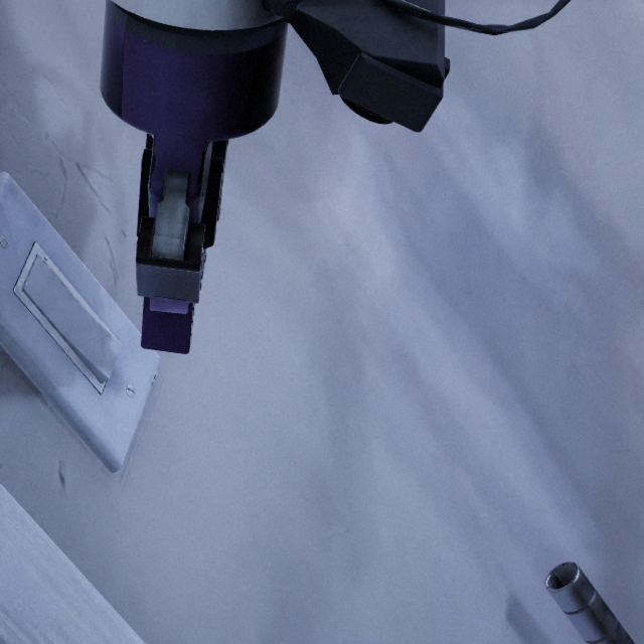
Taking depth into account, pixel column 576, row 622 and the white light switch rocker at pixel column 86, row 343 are 16 in apart.
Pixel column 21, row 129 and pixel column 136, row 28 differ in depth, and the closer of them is pixel column 136, row 28.
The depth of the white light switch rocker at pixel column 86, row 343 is 42 in.
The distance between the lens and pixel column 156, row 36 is 37 in.
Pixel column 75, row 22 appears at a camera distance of 47 in.
